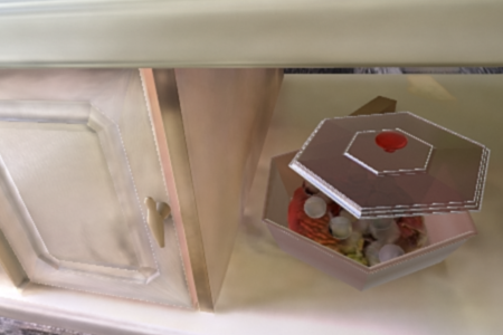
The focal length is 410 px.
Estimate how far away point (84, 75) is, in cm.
31.2
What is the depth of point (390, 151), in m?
0.528
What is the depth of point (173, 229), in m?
0.392
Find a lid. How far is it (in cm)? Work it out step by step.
Location: (360, 147)
Endpoints: (296, 170), (488, 159)
Apparent span = sqrt((488 - 296)**2 + (170 - 159)**2) = 192 px
Real span ~ 23.2 cm
Depth = focal length * real span / apparent span = 410 * 23.2 / 192 = 49.5 cm
